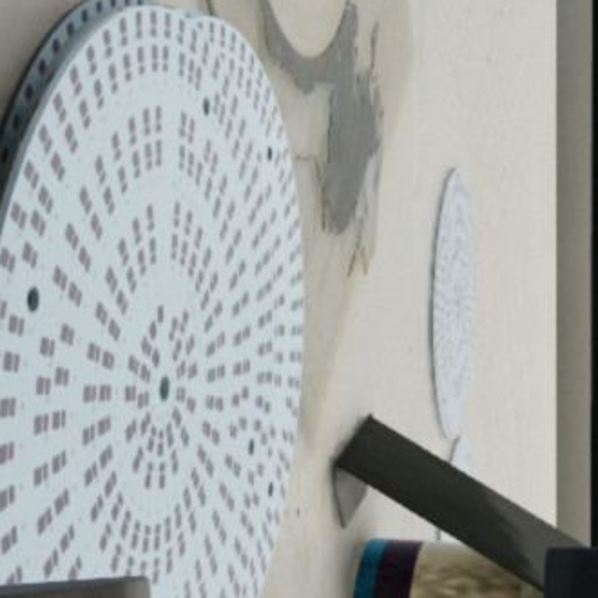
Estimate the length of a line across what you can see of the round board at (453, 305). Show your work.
Physical span ≈ 12.7 cm
Endpoints: (453, 168), (453, 438)
Span in pixels = 438 − 168 = 270 px
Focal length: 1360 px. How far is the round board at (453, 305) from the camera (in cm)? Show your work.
Depth = focal length × physical span / span in pixels = 1360 × 12.7 / 270 = 64.0 cm
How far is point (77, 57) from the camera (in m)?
0.194
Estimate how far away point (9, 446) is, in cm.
17.6
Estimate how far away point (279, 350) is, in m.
0.304
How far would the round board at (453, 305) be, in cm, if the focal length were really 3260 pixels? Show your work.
Depth = focal length × physical span / span in pixels = 3260 × 12.7 / 270 = 153.3 cm
